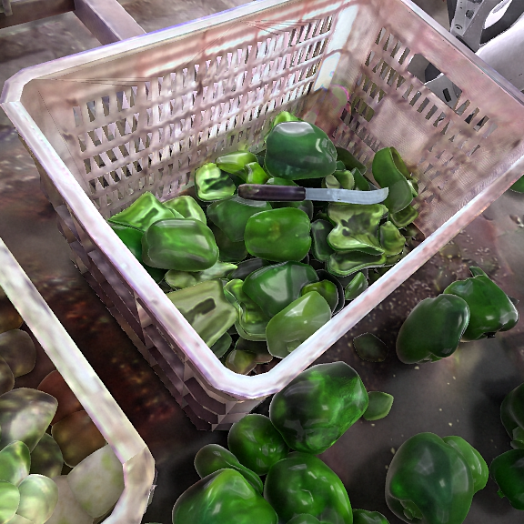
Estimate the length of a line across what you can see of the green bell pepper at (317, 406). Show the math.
True span ≈ 11.6 cm
Endpoints: (282, 436), (358, 374)
Apparent span = √((358 - 282)² + (436 - 374)²) = 98 px
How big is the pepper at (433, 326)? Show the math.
True span ≈ 11.1 cm
Endpoints: (417, 363), (449, 293)
Apparent span = √((449 - 417)² + (363 - 293)²) = 77 px
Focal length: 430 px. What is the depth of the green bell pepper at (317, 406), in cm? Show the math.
Distance = focal length · true span / apparent span = 430 · 11.6 / 98 = 50.9 cm
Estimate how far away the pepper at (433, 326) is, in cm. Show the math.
Distance = focal length · true span / apparent span = 430 · 11.1 / 77 = 62.0 cm
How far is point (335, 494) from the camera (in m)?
0.438
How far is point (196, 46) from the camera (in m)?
0.472
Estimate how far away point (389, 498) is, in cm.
52.5
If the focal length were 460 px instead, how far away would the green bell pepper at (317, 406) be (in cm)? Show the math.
Distance = focal length · true span / apparent span = 460 · 11.6 / 98 = 54.4 cm
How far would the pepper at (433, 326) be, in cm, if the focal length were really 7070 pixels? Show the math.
Distance = focal length · true span / apparent span = 7070 · 11.1 / 77 = 1019.2 cm
